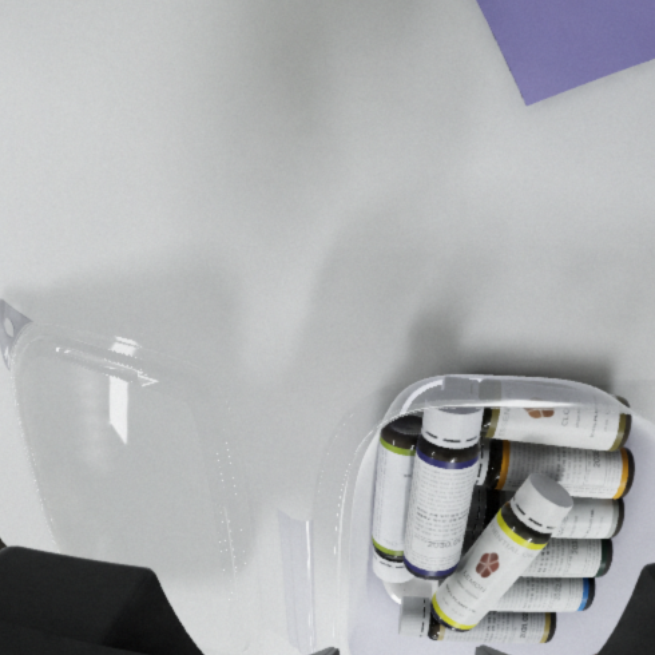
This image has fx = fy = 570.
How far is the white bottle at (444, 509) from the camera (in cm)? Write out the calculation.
Actual span ≈ 2.3 cm
Edges: (409, 504), (468, 513)
Span in the image = √((468 - 409)² + (513 - 504)²) = 60 px
Depth = focal length · actual span / span in the image = 570 · 2.3 / 60 = 21.9 cm
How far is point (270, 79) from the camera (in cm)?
20.6
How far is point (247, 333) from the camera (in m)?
0.234
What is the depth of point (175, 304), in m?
0.231
